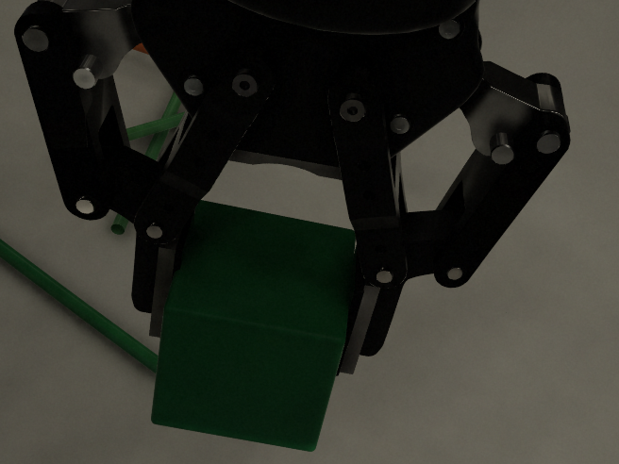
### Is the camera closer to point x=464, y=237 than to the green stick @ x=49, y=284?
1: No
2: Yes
2

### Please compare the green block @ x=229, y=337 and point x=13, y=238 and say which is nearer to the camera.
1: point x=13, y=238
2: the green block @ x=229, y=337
2

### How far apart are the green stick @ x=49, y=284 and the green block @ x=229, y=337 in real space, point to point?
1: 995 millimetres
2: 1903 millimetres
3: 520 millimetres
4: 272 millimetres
4

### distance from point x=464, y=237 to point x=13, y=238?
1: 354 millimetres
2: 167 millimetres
1

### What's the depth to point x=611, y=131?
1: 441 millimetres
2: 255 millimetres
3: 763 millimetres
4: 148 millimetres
3

